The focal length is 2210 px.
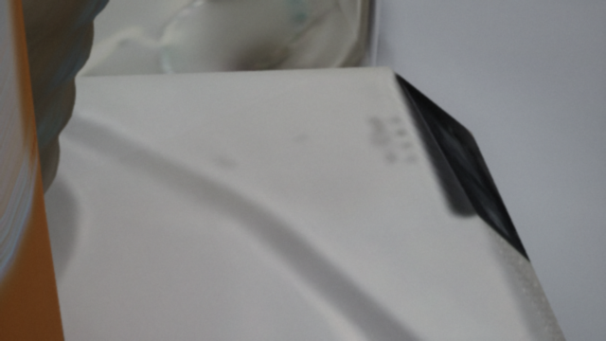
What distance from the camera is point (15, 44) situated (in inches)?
15.54

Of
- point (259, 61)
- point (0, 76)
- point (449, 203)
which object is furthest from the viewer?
point (259, 61)

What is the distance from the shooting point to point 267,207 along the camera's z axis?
1.988 ft

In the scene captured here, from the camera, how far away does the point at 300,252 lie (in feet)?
1.943

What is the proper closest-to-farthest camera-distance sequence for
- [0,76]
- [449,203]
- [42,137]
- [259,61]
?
[0,76] < [42,137] < [449,203] < [259,61]

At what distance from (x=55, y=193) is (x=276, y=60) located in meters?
0.158

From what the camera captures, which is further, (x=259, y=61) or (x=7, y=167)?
(x=259, y=61)

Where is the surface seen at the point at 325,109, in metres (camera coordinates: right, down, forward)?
(0.006, -0.018, 0.641)

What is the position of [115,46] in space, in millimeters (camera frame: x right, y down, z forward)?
(-62, -41, 732)

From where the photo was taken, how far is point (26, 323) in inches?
17.06

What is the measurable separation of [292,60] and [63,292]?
18.9 cm

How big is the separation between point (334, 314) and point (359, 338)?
11mm

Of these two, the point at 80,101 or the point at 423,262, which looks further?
the point at 80,101

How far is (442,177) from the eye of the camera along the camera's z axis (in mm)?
619

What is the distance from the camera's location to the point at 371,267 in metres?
0.588

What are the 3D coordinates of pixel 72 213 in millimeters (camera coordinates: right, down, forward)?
(-63, 12, 602)

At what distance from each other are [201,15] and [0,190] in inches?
12.87

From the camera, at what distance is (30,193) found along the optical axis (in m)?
0.419

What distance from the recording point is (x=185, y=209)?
0.604 meters

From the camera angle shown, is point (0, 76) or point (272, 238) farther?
point (272, 238)

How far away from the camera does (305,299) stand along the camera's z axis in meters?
0.578

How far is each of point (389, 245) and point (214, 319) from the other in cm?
5.4

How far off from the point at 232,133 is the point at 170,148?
0.062ft
